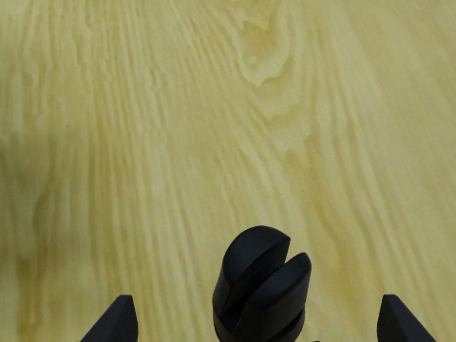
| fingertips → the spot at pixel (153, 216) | 0.223 m |
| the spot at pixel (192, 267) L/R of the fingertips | Left |
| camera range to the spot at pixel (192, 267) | 0.328 m |
